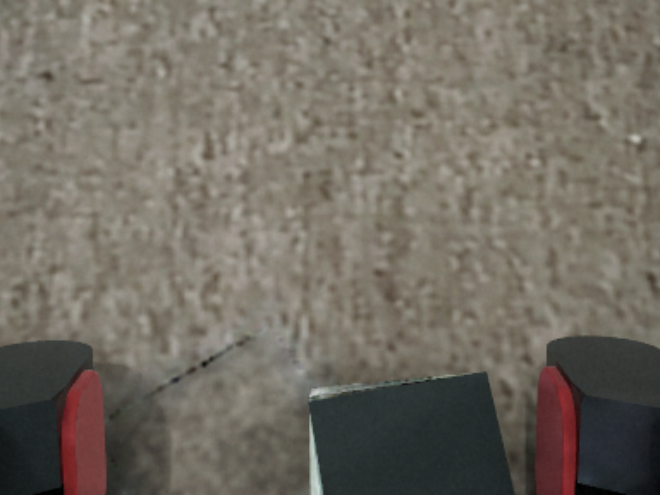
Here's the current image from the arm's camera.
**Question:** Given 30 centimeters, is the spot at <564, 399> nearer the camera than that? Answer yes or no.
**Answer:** yes

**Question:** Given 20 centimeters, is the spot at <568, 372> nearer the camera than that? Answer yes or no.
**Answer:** yes

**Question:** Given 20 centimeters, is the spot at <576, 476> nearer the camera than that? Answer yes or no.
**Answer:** yes

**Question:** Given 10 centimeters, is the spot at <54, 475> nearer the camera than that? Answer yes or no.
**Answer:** no

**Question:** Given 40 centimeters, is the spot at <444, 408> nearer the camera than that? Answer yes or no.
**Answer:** yes

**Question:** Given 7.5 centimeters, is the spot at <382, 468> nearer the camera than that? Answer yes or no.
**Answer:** no

